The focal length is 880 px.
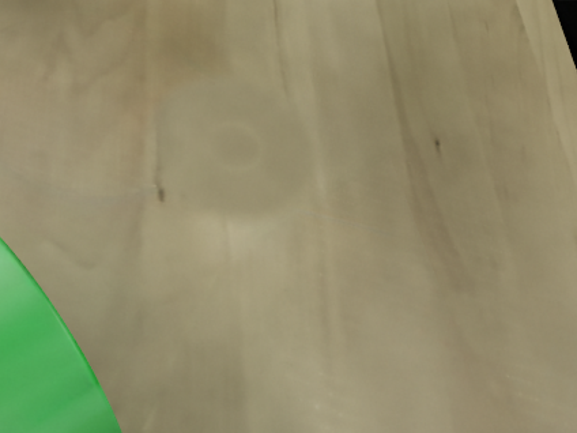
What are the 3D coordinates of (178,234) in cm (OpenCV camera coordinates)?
(-4.7, 0.8, 37.5)

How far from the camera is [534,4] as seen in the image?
20.48 inches

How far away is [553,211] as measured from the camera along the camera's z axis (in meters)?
0.443

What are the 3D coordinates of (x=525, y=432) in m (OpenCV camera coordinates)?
(0.092, 0.084, 0.377)

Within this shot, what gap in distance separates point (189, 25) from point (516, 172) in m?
0.175

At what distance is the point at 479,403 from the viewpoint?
0.378 metres

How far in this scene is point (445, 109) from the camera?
1.501 feet

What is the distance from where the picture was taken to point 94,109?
15.53 inches

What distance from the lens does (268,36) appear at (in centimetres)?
45.0

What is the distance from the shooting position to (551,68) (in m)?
0.496

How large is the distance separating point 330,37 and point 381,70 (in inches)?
1.24

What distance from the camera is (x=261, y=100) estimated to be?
42.6 centimetres

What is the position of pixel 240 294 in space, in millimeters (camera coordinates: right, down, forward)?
(-21, 32, 369)

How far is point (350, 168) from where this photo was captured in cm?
42.1

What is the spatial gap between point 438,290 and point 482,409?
0.170 feet
